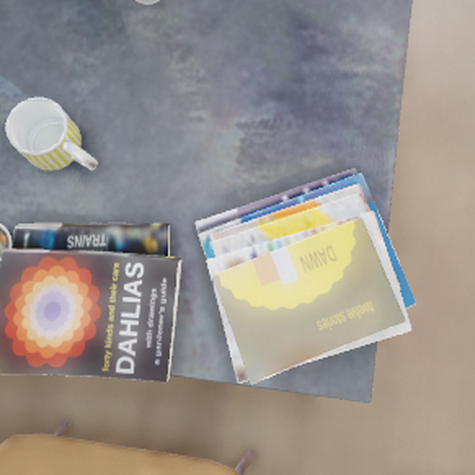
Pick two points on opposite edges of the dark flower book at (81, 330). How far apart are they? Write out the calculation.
Actual size ≈ 15.7 cm
Opposite edges: (80, 375), (85, 251)
Size in the image = sqrt((85 - 80)^2 + (375 - 251)^2) = 124 px
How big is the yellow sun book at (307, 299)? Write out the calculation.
Actual size ≈ 20.1 cm
Opposite edges: (232, 329), (383, 269)
Size in the image = sqrt((383 - 232)^2 + (329 - 269)^2) = 162 px
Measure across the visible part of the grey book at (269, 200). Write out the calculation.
Actual size ≈ 23.5 cm
Opposite edges: (196, 228), (355, 168)
Size in the image = sqrt((355 - 196)^2 + (228 - 168)^2) = 170 px
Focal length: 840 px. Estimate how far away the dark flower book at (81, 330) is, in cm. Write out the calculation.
Depth = focal length * actual size / size in the image = 840 * 15.7 / 124 = 106.4 cm
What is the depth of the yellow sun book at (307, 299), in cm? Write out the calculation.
Depth = focal length * actual size / size in the image = 840 * 20.1 / 162 = 104.2 cm
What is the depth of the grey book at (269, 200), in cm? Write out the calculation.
Depth = focal length * actual size / size in the image = 840 * 23.5 / 170 = 116.1 cm
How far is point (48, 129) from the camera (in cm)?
120.0
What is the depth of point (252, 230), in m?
1.103
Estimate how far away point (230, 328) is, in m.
1.050
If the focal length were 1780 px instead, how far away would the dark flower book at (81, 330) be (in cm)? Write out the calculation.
Depth = focal length * actual size / size in the image = 1780 * 15.7 / 124 = 225.4 cm
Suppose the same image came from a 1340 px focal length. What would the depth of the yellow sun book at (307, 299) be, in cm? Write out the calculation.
Depth = focal length * actual size / size in the image = 1340 * 20.1 / 162 = 166.3 cm
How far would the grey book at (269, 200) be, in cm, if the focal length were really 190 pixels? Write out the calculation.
Depth = focal length * actual size / size in the image = 190 * 23.5 / 170 = 26.3 cm
